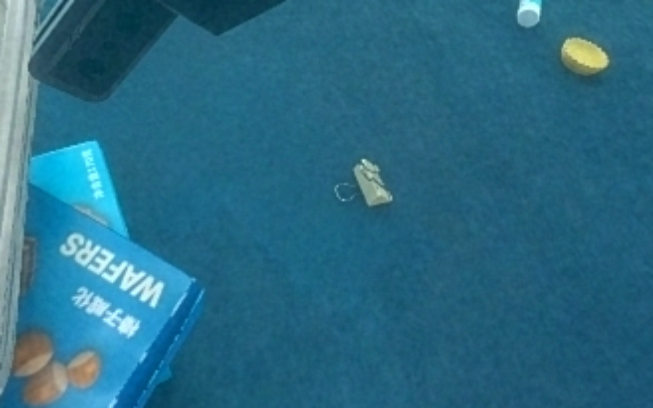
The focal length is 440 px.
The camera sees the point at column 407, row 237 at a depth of 0.336 m.
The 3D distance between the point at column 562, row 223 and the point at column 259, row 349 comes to 0.248 m.
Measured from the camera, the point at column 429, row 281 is 0.324 m away.
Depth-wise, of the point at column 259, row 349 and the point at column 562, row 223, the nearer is the point at column 259, row 349.
